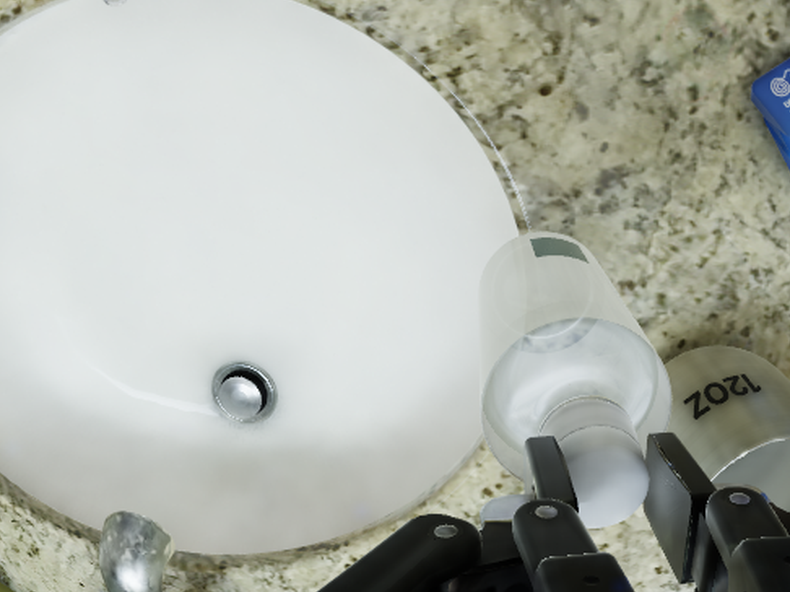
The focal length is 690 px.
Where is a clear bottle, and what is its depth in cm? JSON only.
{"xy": [584, 339], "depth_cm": 18.5}
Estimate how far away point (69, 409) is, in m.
0.480
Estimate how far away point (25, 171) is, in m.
0.417
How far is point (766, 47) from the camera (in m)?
0.301
